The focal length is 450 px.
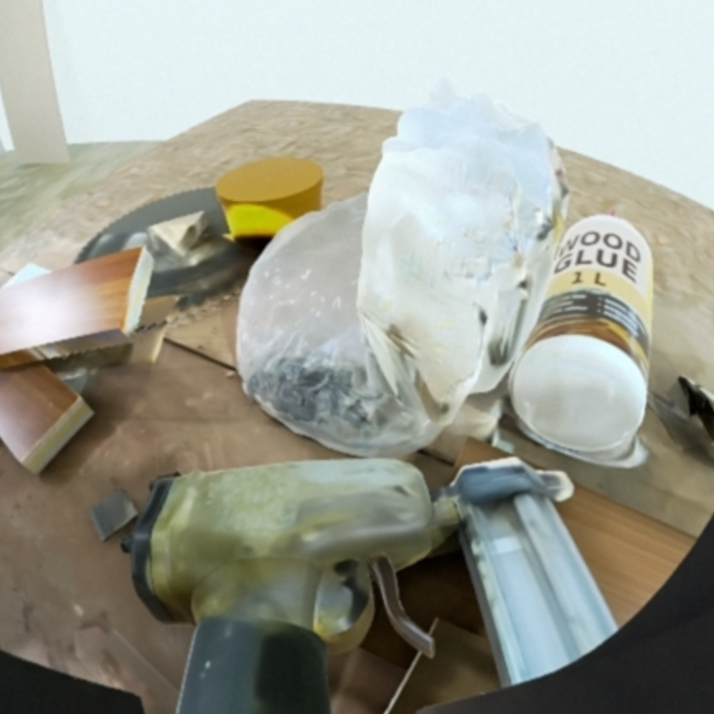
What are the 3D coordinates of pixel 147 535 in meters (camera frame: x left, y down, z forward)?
(0.079, 0.066, 0.145)

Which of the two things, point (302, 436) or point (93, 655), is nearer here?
point (93, 655)

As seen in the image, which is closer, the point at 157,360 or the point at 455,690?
the point at 455,690

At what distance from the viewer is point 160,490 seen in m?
0.170

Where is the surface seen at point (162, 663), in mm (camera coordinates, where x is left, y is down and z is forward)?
(92, 142, 160)

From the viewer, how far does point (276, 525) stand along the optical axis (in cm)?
14.5

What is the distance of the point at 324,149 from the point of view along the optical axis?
547 millimetres

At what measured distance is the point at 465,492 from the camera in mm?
164

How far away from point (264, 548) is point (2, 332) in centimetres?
26.9

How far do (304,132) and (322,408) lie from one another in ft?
1.693

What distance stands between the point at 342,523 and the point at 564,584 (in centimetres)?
8.0

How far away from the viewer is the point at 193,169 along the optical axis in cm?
53.2

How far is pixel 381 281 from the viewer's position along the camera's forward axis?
16.2 centimetres

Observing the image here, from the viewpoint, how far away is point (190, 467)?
0.771ft

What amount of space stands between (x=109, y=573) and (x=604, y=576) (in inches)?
9.70

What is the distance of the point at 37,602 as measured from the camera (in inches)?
6.82

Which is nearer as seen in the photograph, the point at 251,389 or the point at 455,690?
the point at 455,690
